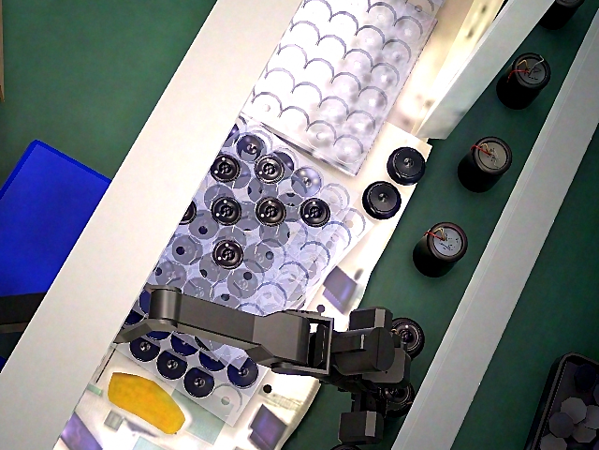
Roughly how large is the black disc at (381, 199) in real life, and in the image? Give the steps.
True span ~ 5.9 cm
Edge pixels: (369, 215), (393, 185)
Span in pixels = sqrt((393 - 369)**2 + (215 - 185)**2) = 38 px
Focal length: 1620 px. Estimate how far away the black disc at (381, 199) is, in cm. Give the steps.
Distance = focal length * true span / span in pixels = 1620 * 5.9 / 38 = 251.5 cm
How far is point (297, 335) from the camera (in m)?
2.06
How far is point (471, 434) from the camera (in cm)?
238.1
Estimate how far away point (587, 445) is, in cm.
236.9
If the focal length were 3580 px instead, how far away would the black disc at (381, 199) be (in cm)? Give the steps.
Distance = focal length * true span / span in pixels = 3580 * 5.9 / 38 = 555.8 cm
